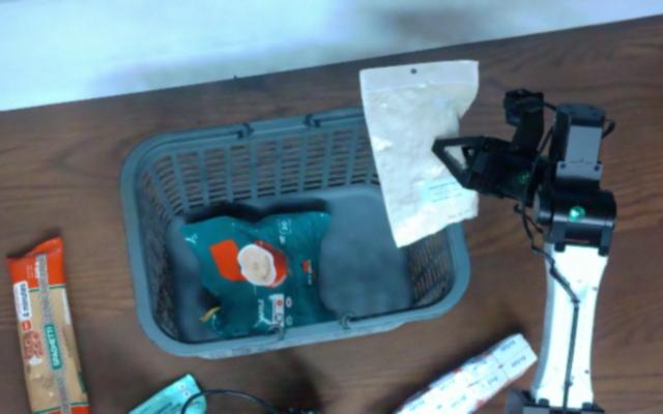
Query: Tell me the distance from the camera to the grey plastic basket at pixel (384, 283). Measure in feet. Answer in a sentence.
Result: The depth of the grey plastic basket at pixel (384, 283) is 6.1 feet.
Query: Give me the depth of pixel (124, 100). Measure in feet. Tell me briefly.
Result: The camera is separated from pixel (124, 100) by 6.4 feet.
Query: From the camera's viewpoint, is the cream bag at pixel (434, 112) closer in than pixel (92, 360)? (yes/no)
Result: yes
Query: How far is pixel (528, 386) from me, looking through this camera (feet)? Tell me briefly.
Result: The camera is separated from pixel (528, 386) by 6.1 feet.
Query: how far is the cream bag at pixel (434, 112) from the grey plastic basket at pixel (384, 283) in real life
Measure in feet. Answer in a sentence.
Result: distance from the grey plastic basket at pixel (384, 283) to the cream bag at pixel (434, 112) is roughly 1.3 feet
